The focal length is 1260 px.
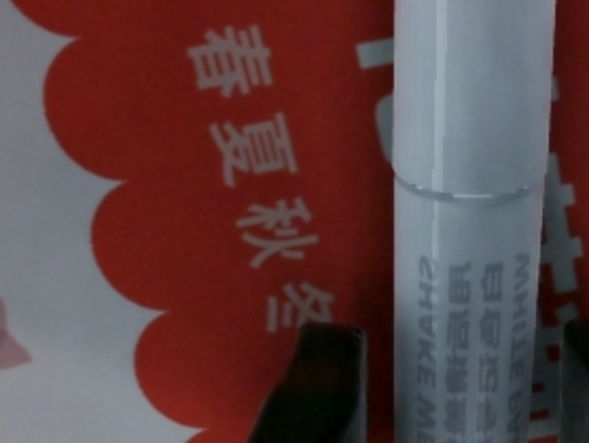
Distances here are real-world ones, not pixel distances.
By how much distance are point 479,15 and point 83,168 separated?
4.6 centimetres

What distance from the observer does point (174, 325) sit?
0.139m

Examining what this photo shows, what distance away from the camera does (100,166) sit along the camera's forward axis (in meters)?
0.132

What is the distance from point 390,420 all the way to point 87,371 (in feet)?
0.113

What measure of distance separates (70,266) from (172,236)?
1.2cm

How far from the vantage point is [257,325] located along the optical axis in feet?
0.453

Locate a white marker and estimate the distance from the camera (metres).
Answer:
(467, 331), 0.121 metres

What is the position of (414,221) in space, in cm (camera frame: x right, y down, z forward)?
(1.1, 0.0, 12.0)

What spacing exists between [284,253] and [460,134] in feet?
0.095

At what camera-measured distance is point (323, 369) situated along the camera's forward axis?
0.393 feet

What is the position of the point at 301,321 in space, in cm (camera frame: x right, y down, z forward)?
(0.1, 1.1, 13.8)

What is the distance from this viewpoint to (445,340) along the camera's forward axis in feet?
0.401

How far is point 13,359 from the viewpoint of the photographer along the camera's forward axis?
0.463ft

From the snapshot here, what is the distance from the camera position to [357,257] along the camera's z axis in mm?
134

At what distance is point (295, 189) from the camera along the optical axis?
13.2 centimetres
